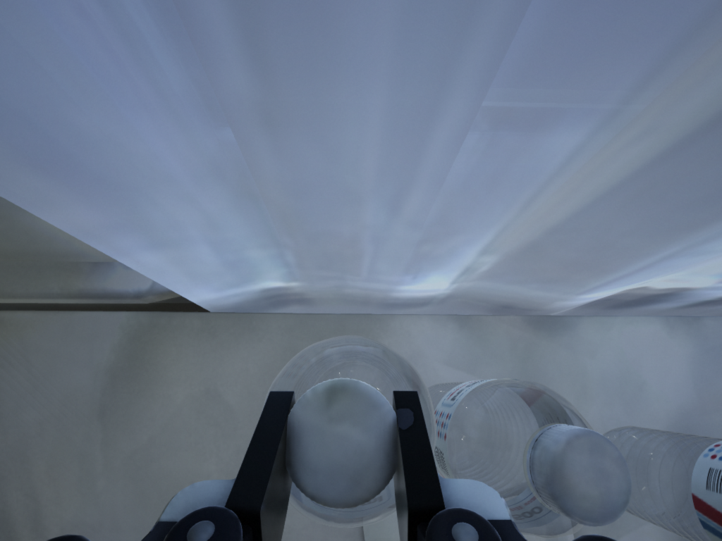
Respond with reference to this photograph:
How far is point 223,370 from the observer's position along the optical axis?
0.312 metres

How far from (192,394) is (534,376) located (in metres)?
0.289

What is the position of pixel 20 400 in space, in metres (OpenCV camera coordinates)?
(-0.275, 0.105, 0.299)

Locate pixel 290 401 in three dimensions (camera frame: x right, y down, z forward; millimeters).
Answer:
(-18, 34, 96)

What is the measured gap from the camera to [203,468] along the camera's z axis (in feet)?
0.949

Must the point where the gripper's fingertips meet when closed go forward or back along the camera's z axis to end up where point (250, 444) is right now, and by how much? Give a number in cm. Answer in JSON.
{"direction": "back", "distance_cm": 2.4}

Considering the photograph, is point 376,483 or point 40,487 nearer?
point 376,483

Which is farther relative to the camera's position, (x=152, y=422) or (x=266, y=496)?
(x=152, y=422)

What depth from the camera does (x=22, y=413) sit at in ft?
0.972

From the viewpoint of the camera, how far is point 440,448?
186 mm

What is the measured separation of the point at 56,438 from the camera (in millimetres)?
292

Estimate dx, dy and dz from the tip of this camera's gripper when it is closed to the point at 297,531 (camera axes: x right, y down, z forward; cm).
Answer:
(-4.4, 15.3, 17.4)

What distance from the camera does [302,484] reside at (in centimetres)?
8.6

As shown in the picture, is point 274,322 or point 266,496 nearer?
point 266,496

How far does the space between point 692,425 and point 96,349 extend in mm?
505

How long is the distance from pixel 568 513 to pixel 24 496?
0.370m

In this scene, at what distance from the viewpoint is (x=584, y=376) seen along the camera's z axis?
1.052 ft

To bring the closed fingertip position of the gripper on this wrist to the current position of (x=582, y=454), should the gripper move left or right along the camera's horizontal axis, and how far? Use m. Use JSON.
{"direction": "right", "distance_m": 0.078}

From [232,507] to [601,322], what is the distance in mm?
361

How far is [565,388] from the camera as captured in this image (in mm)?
317

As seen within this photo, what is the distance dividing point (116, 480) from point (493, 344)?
0.322m

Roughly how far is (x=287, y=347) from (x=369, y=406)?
0.785ft

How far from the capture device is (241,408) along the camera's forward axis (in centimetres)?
30.3

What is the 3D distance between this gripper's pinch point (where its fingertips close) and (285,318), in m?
0.230

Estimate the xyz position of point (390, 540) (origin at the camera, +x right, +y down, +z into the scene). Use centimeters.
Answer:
(2.2, 20.2, 27.6)
